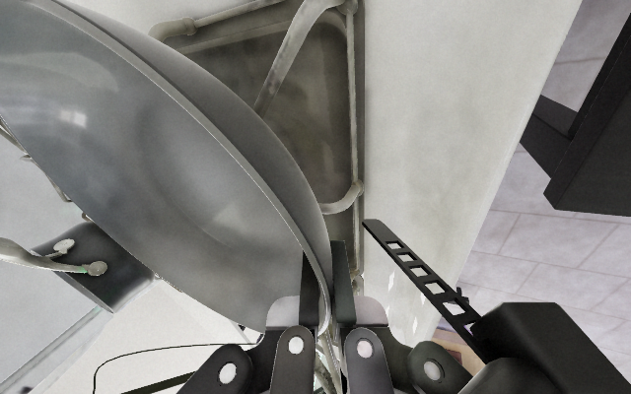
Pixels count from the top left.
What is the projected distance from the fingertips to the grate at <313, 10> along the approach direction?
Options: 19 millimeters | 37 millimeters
37 millimeters
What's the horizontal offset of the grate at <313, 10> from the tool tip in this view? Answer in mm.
5 millimeters to the left.
